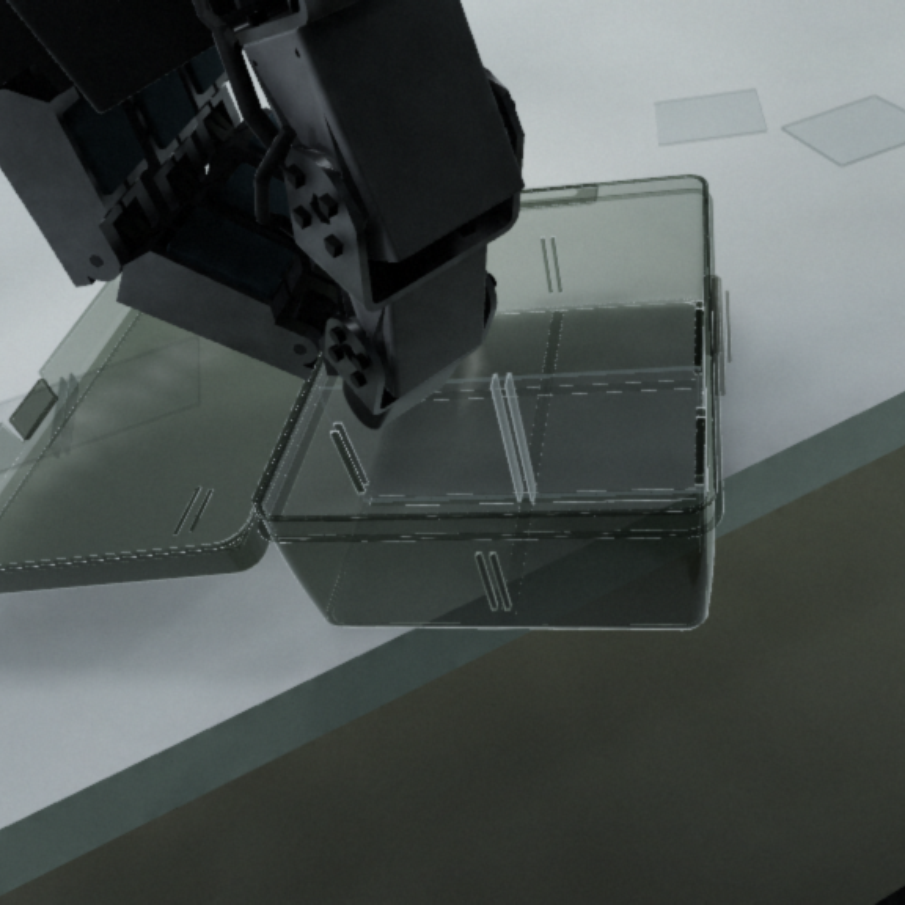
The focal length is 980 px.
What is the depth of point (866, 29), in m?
0.519
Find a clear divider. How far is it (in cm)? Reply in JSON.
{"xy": [718, 124], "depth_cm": 46.4}
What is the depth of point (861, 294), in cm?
35.1
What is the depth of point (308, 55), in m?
0.160
